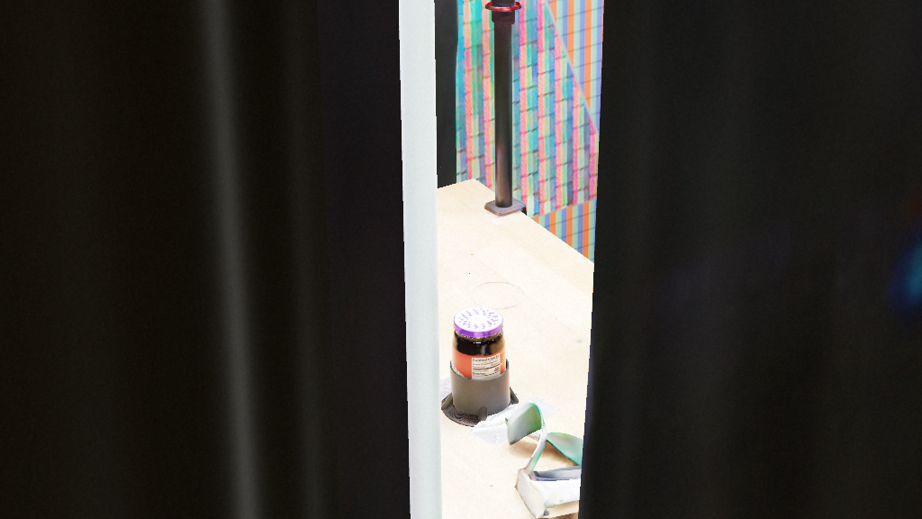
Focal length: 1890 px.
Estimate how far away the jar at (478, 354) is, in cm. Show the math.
Real size ≈ 7.1 cm
Opposite edges: (451, 354), (505, 354)
Size in the image = 505 - 451 = 54 px
Distance = focal length * real size / size in the image = 1890 * 7.1 / 54 = 248.5 cm
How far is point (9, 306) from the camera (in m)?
1.219
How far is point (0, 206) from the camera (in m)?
1.188
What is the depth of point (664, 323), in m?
1.651
